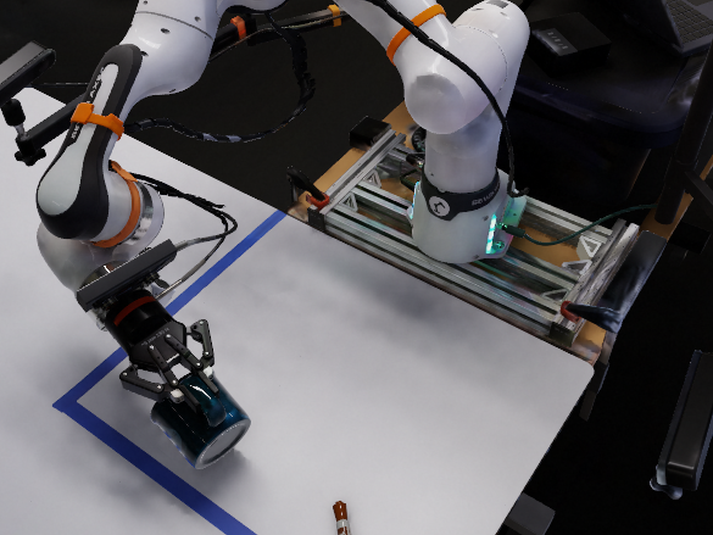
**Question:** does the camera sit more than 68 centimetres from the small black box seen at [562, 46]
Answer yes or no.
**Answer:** yes

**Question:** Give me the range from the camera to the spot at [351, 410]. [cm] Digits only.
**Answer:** 115.8

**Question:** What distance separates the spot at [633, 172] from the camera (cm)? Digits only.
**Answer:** 136.9

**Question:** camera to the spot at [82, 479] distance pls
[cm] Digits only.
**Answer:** 109.0

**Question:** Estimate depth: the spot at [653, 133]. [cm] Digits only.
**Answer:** 124.8

